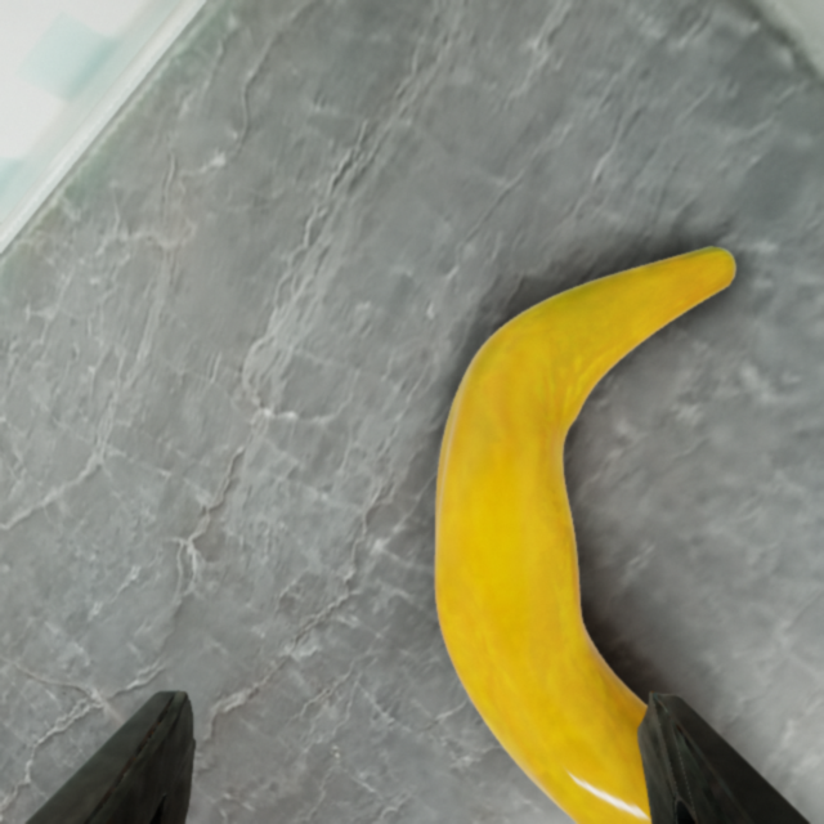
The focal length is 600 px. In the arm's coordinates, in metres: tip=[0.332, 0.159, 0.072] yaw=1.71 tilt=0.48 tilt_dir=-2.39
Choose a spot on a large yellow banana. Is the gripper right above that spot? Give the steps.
Large yellow banana: at (510, 653)
Where the gripper would land: (468, 622)
Offset right in the picture ≈ 0.010 m
Offset up in the picture ≈ -0.004 m
Picture right, in the arm's axes = (cos(yaw), sin(yaw)) = (cos(1.71), sin(1.71)) = (-0.139, 0.990)
Picture up, in the arm's axes = (-sin(yaw), cos(yaw)) = (-0.990, -0.139)
Move = offset right · picture right + offset up · picture up = 0.010 · (-0.139, 0.990) + (-0.004) · (-0.990, -0.139) = (0.003, 0.010) m
Target = tip + move = (0.332, 0.159) + (0.003, 0.010) = (0.335, 0.169) m
Length of the move = √(0.003² + 0.010²) = 0.010 m
Lined up (within 0.02 m)? 0.010 < 0.02, so yes
